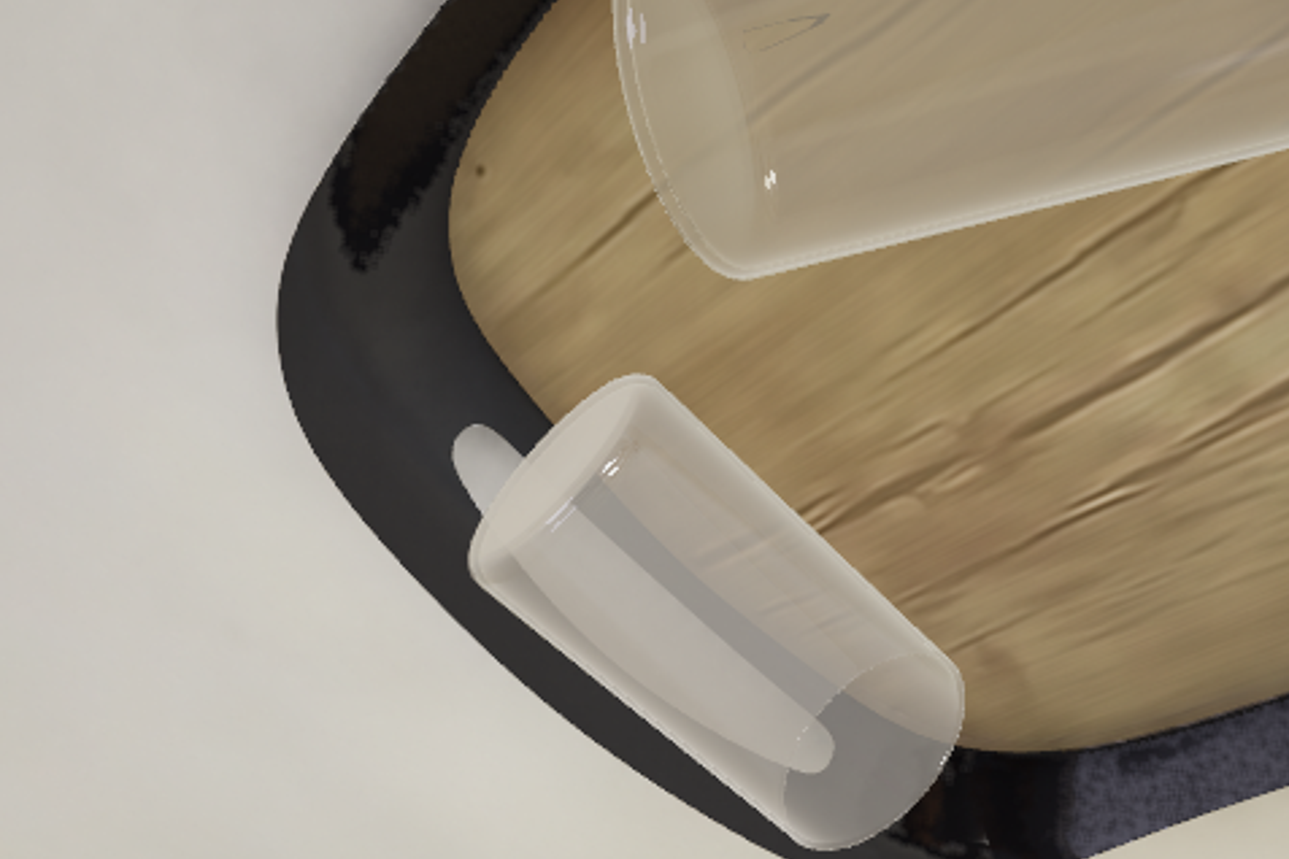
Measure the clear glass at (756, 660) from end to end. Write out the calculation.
True span: about 13.0 cm
Opposite edges: (532, 449), (912, 807)
Span in the image = sqrt((912 - 532)^2 + (807 - 449)^2) = 522 px
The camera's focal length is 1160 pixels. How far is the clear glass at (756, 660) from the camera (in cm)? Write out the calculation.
Depth = focal length * true span / span in the image = 1160 * 13.0 / 522 = 28.9 cm
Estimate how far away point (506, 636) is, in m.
0.32
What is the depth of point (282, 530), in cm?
37.5
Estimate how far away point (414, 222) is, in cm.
27.3
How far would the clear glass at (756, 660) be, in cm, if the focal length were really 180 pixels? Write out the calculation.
Depth = focal length * true span / span in the image = 180 * 13.0 / 522 = 4.5 cm
